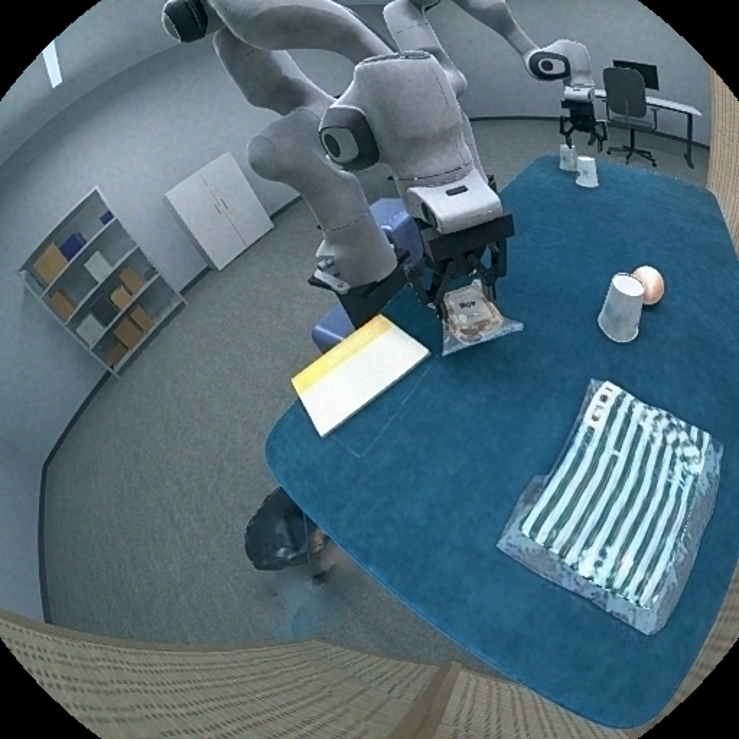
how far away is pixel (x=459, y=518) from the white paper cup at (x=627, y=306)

36.4 centimetres

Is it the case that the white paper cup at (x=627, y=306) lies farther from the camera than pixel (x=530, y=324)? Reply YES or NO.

NO

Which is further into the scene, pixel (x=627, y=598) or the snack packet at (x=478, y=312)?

the snack packet at (x=478, y=312)

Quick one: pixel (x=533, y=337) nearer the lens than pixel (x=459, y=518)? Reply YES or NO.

NO

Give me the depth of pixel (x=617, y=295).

33.6 centimetres

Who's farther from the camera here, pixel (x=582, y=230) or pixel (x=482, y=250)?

pixel (x=582, y=230)

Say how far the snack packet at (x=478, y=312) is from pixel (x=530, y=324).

12.0 centimetres

